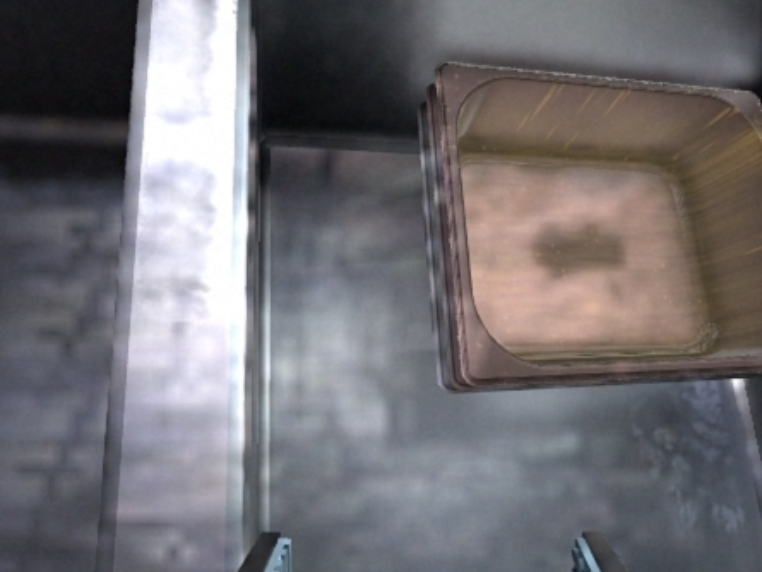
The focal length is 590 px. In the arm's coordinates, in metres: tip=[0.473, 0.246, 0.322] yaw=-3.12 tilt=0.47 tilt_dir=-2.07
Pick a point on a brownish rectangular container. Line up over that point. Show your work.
Brownish rectangular container: at (588, 271)
Spot straight below the gripper: (314, 483)
Gap right in the image ≈ 0.243 m
Gap up in the image ≈ 0.189 m
Image right, in the arm's axes = (cos(yaw), sin(yaw)) = (cos(-3.12), sin(-3.12)) = (-1.000, -0.022)
Image up, in the arm's axes = (-sin(yaw), cos(yaw)) = (0.022, -1.000)
Move = gap right × image right + gap up × image up = 0.243 × (-1.000, -0.022) + 0.189 × (0.022, -1.000) = (-0.239, -0.194) m
Goal = tip + move = (0.473, 0.246) + (-0.239, -0.194) = (0.234, 0.052) m
Length of the move = √((-0.239)² + (-0.194)²) = 0.308 m
Lined up to begin with (within 0.02 m)? 0.308 ≥ 0.02, so no
